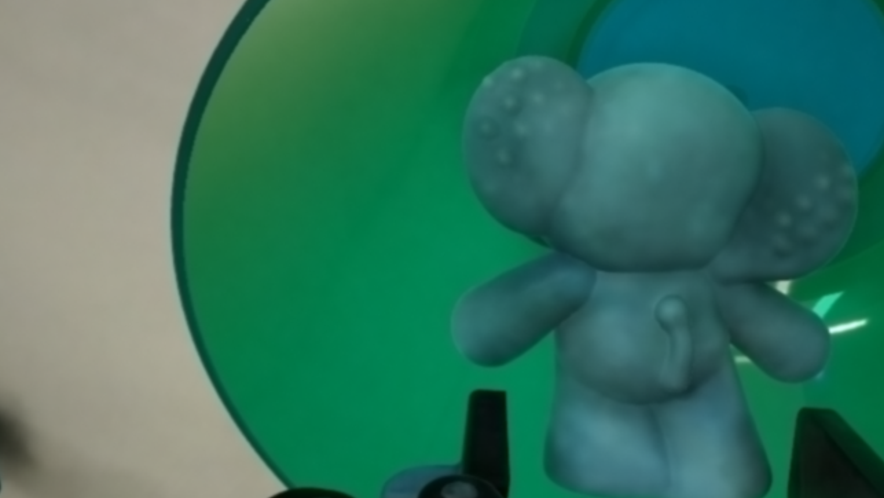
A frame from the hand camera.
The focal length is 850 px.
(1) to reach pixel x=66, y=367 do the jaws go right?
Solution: nope
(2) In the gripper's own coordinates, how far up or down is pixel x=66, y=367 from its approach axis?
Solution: 3.0 cm down
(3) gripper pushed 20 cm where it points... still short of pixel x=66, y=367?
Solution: nope
